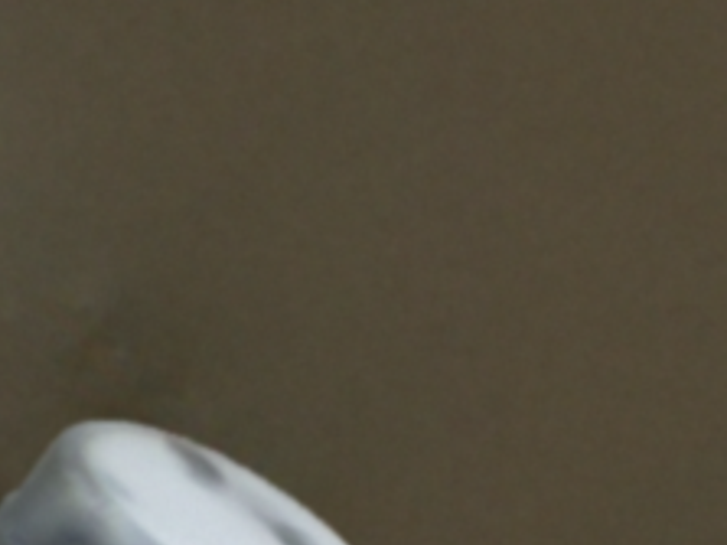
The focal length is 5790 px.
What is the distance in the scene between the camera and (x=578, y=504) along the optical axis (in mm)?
926

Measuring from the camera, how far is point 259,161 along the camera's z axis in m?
0.906

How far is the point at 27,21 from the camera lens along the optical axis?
898 mm

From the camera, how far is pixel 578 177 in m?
0.908

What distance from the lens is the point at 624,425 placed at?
0.922 meters

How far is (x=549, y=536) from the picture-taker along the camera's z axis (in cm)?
92.7

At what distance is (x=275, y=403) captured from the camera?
91.9 cm

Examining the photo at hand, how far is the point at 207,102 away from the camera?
90.3 cm

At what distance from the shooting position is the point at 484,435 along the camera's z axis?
3.024ft
